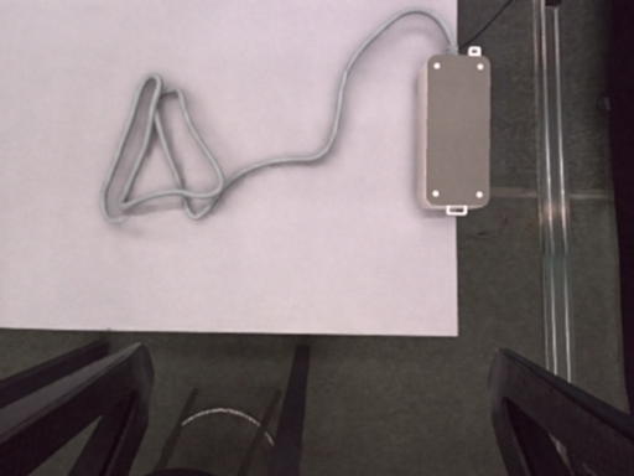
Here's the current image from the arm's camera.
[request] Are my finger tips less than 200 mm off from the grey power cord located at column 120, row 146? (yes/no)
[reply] No.
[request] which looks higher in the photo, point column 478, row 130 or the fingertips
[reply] Point column 478, row 130.
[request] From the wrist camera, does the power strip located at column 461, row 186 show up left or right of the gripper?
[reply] Right.
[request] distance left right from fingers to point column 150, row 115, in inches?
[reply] Left by 7.6 in.
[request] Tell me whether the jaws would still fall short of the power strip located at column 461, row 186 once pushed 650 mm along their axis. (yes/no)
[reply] No.
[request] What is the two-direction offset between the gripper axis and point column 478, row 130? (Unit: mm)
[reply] Right by 171 mm and up by 30 mm.
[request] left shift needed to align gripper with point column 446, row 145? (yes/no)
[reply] No.
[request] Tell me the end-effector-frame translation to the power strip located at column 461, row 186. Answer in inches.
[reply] Right by 6.0 in, down by 1.0 in and forward by 11.0 in.
